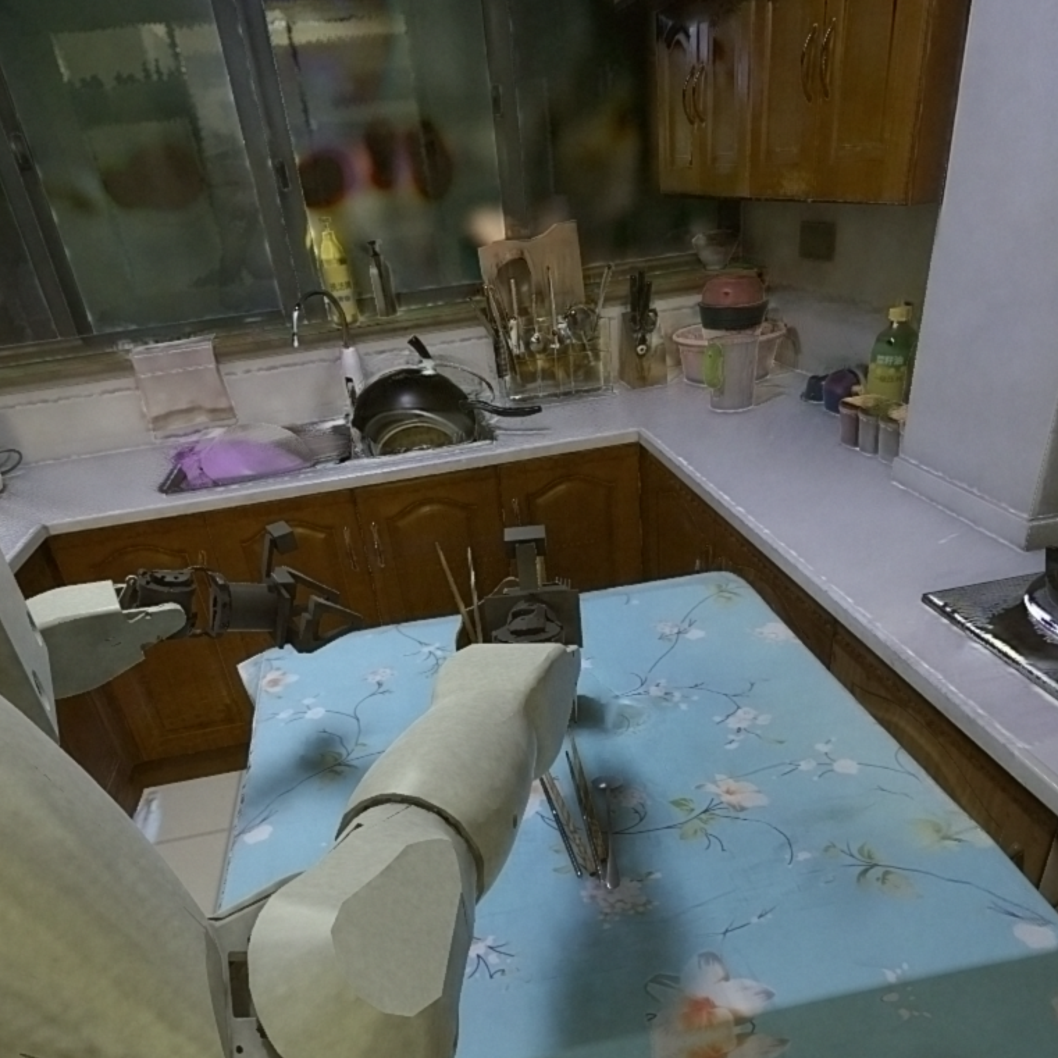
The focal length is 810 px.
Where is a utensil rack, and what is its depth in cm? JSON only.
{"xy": [580, 377], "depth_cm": 231.5}
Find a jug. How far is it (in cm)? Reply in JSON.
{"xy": [738, 385], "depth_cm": 201.0}
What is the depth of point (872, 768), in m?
0.946
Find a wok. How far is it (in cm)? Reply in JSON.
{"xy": [377, 430], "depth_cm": 201.0}
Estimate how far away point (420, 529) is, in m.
2.047
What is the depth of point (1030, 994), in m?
0.733
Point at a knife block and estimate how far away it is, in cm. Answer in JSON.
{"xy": [643, 360], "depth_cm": 228.5}
